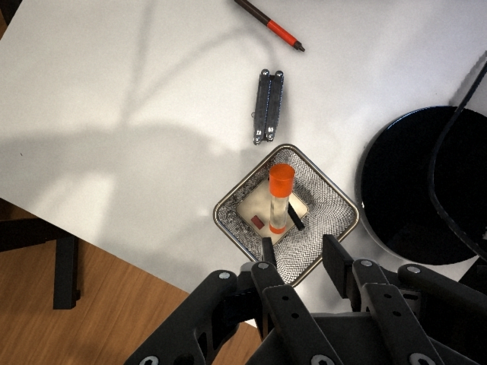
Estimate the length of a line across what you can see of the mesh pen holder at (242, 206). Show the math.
Actual size ≈ 9.8 cm
Edges: (245, 255), (326, 175)
Apparent size = √((326 − 245)² + (255 − 175)²) = 114 px
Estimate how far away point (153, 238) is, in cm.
32.4
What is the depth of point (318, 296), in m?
0.313
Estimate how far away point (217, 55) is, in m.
0.339
